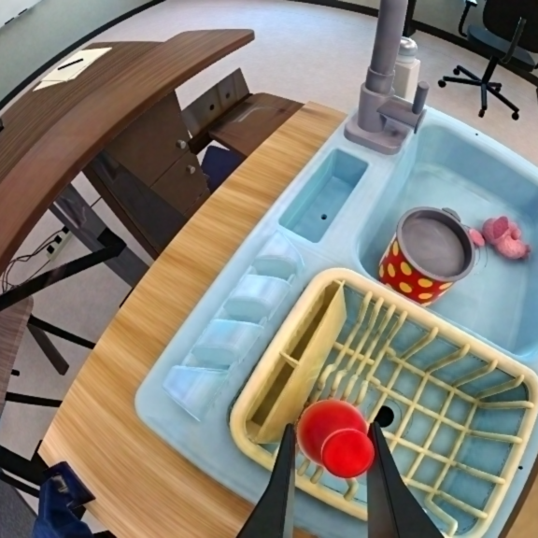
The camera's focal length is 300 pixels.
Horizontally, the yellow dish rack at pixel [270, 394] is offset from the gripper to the left.
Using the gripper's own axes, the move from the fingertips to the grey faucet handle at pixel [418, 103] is 7 cm to the right, 13 cm up and 16 cm forward.
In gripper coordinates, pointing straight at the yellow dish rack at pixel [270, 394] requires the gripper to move down.
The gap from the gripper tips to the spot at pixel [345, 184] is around 22 cm.
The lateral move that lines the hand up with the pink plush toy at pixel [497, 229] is 17 cm to the right.
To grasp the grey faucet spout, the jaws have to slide right.
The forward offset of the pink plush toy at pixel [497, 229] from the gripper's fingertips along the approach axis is 18 cm.
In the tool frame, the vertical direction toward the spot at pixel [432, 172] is up.
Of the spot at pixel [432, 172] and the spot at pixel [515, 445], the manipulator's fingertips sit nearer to the spot at pixel [515, 445].
